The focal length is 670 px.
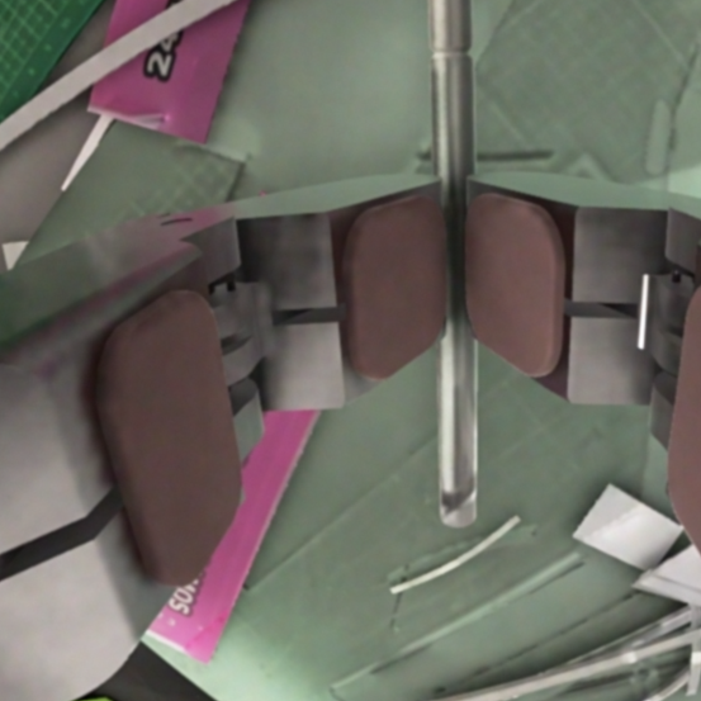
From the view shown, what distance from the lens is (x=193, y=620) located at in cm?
27.1

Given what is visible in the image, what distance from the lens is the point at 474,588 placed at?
237mm

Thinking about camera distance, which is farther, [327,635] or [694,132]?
[327,635]

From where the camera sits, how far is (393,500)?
229 millimetres

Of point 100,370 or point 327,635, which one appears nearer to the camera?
point 100,370

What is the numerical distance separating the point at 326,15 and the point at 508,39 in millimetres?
52

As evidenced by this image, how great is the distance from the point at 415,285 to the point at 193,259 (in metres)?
0.054

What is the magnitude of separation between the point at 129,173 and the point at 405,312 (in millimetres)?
130

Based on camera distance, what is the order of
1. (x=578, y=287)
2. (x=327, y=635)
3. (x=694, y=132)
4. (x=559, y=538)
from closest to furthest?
(x=578, y=287) < (x=694, y=132) < (x=559, y=538) < (x=327, y=635)

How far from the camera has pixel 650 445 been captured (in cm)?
20.2

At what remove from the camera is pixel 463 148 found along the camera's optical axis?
13.0 cm

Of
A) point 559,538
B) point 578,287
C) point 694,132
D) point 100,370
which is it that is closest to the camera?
point 100,370

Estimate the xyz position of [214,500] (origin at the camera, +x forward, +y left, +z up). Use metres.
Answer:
(0.075, 0.016, -0.017)

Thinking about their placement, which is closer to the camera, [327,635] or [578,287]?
[578,287]

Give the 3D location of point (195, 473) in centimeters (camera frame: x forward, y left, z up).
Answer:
(7.0, 1.7, -1.3)

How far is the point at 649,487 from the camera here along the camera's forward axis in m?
0.207

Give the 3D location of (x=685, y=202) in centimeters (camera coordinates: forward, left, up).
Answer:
(8.9, -4.9, 2.3)

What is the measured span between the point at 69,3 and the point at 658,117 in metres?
0.186

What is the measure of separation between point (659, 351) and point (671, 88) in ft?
0.362

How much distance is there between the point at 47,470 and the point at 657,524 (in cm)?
20.9

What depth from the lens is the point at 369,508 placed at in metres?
0.233

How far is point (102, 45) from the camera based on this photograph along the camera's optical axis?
0.192m

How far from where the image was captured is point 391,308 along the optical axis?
0.372 feet
